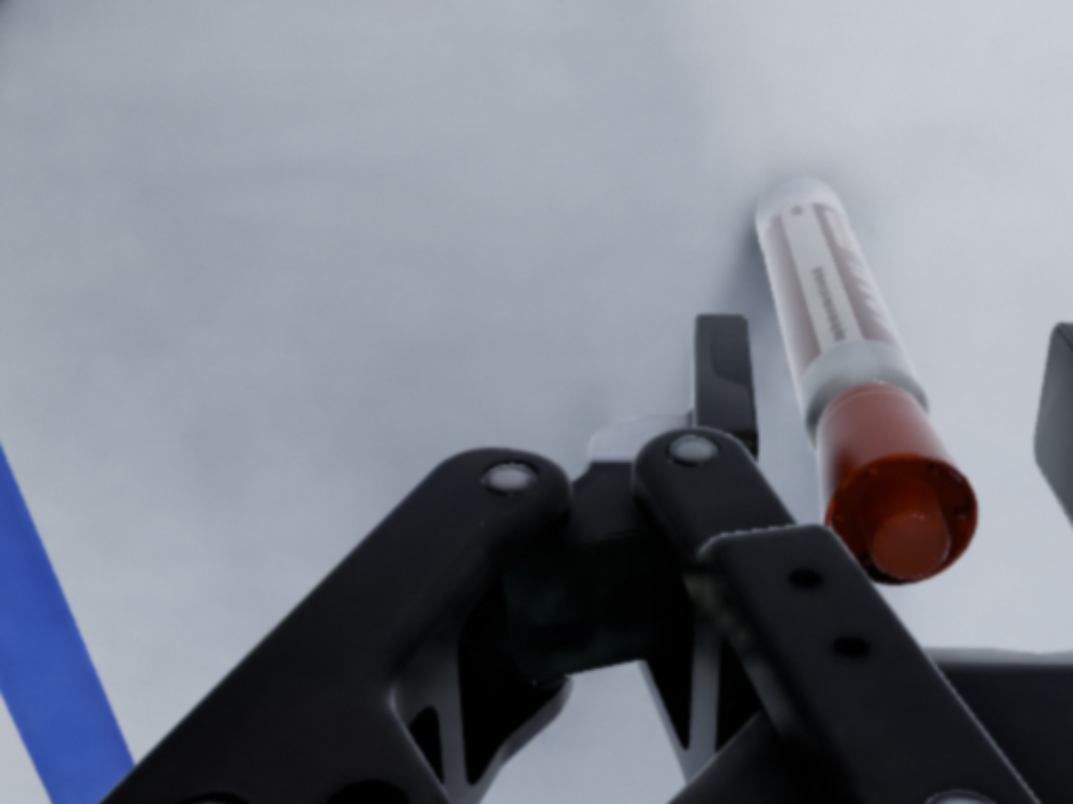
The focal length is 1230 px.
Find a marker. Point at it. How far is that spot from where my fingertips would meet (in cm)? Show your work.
Where the fingertips would meet: pixel (890, 377), depth ~ 17.5 cm
Marker: pixel (836, 342), depth ~ 17.3 cm
Forward = object depth - fingertip depth = 17.3 - 17.5 = -0.2 cm
Right of the fingertips ~ -0.8 cm
Down from the fingertips ~ -0.5 cm
Total distance = sqrt(forward**2 + right**2 + down**2) = sqrt((-0.2)**2 + (-0.8)**2 + (-0.5)**2) = 1.0 cm
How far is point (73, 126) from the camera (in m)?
0.24
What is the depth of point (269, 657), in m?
0.09
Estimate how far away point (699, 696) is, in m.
0.11
